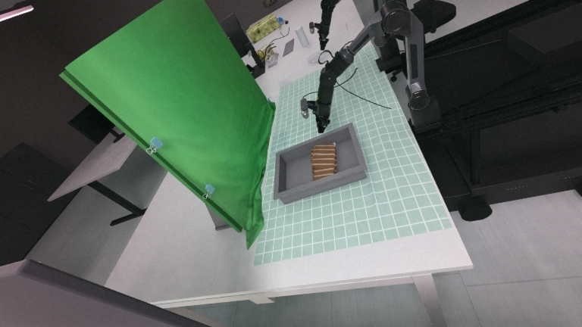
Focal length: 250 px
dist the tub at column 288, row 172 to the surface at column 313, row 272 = 47.6 cm
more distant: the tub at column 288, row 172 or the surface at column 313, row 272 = The tub at column 288, row 172
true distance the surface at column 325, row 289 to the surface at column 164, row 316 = 49.3 cm
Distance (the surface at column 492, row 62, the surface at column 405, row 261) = 96.8 cm
